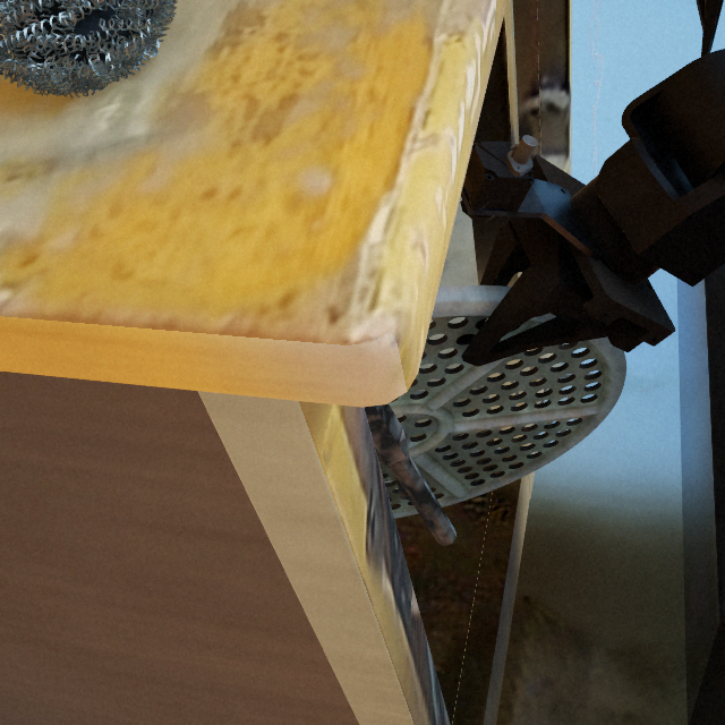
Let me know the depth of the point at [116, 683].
Around 55.8 centimetres.
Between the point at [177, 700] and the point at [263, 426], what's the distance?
32.9 centimetres or so.
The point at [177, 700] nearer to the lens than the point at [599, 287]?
no
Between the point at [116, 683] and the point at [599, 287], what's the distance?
My estimate is 33.4 centimetres.
